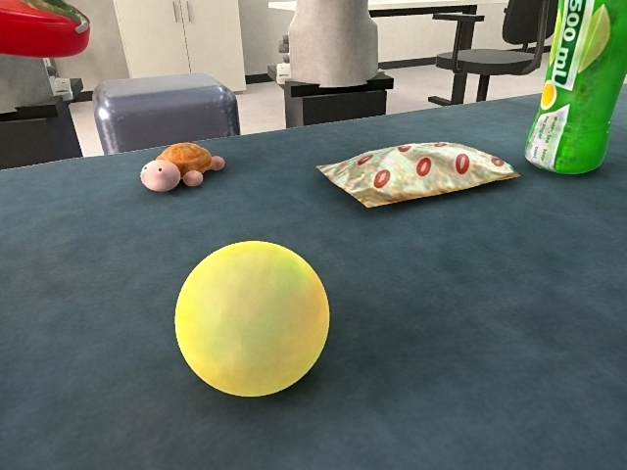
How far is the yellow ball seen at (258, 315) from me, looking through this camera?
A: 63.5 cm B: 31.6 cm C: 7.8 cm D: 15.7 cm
D
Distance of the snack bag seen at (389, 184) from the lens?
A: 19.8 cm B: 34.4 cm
B
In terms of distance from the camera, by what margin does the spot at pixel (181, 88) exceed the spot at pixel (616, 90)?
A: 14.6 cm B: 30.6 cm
B
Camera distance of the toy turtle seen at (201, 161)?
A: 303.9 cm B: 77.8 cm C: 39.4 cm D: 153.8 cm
C
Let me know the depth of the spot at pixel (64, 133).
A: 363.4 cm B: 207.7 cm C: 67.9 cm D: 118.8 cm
C
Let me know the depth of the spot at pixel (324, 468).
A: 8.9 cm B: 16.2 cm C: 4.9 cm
B
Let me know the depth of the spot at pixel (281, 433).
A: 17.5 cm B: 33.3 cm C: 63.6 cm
A
